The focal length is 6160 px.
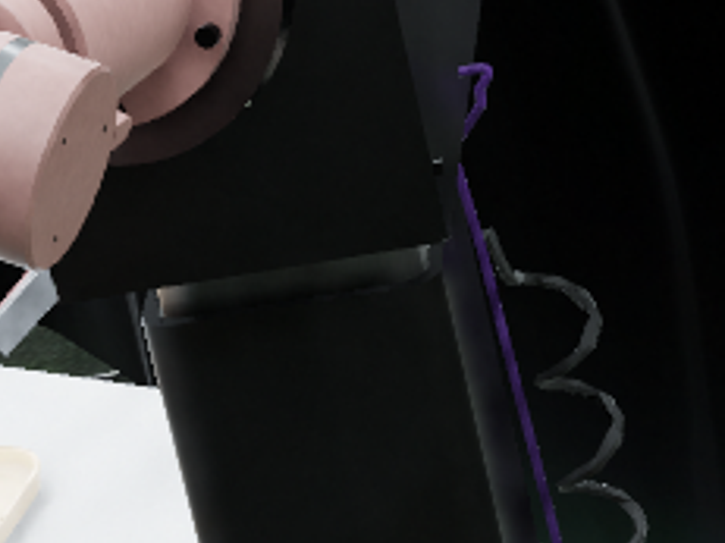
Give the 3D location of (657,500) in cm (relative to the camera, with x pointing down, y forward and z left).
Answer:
(16.4, 440.6, -21.0)

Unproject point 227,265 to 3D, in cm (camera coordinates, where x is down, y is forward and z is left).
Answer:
(-0.3, 271.1, 5.9)

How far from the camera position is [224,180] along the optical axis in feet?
8.837

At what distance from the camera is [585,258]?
431.3cm

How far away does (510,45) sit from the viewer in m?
4.209

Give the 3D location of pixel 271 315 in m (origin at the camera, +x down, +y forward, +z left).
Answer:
(0.020, 2.804, 0.041)

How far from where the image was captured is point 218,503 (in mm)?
2847

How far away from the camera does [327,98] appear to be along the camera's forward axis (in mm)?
2673

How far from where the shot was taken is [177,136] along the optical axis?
8.451 ft

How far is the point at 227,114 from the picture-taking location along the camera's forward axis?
2.565 meters

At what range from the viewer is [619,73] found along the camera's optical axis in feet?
13.799

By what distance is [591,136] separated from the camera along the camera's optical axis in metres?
4.243
